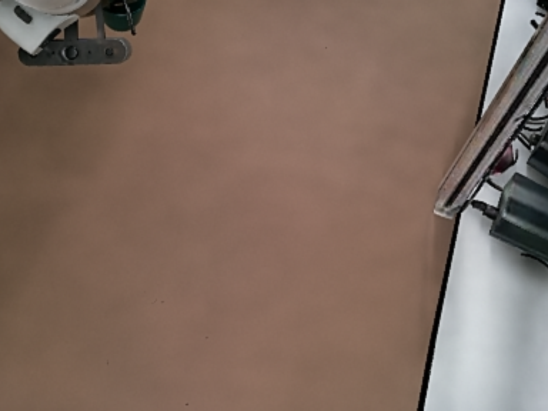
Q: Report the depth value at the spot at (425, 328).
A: 3.9 ft
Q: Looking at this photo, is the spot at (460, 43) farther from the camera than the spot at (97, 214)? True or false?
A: true
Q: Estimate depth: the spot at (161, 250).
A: 3.9 ft
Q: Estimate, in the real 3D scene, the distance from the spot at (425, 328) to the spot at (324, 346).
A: 0.5 ft
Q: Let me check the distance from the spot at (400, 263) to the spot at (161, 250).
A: 1.2 ft
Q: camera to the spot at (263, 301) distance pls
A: 3.9 ft
